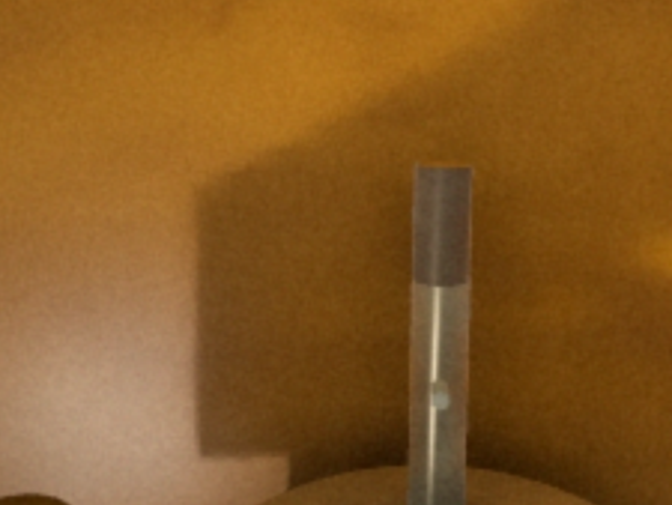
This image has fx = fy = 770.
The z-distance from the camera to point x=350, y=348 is 14.5 cm.
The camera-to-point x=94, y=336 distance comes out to 15.0 cm.
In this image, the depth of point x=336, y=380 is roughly 14.7 cm.
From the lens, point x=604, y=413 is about 14.3 cm away.
